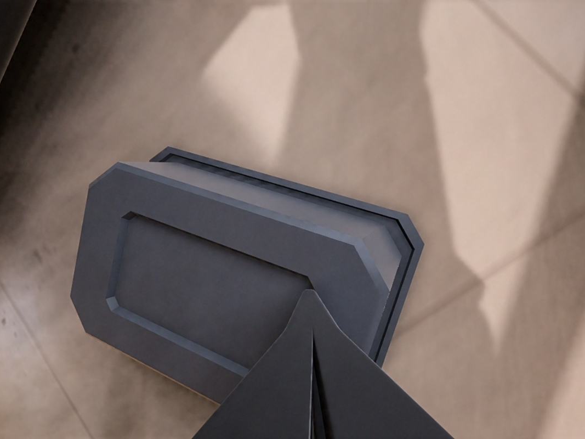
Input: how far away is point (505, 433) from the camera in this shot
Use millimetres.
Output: The depth is 142mm.
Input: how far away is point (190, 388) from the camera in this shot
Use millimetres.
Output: The depth is 134mm.
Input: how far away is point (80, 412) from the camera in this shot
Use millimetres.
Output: The depth is 240mm.
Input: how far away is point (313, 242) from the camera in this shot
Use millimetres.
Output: The depth is 111mm.
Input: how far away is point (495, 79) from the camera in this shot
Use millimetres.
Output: The depth is 135mm.
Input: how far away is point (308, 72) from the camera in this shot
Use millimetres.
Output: The depth is 164mm.
